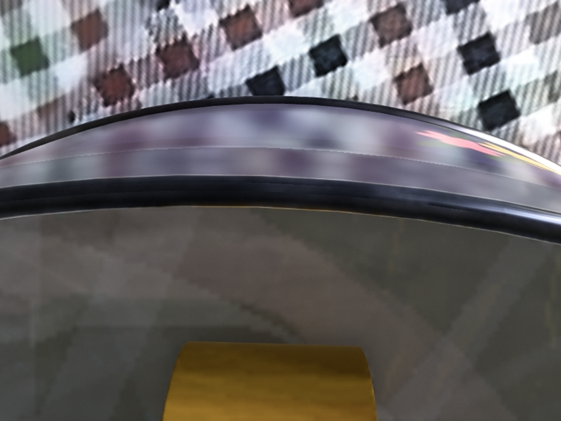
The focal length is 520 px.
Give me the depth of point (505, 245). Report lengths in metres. 0.109 m or so.
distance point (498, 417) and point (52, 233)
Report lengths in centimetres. Roughly 11.0 cm in a straight line.
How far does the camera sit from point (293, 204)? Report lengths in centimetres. 4.2 cm from the camera.
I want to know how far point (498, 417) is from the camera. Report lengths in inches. Estimated at 4.8 in.
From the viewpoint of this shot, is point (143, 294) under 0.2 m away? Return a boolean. true
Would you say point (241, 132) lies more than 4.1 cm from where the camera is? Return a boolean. true
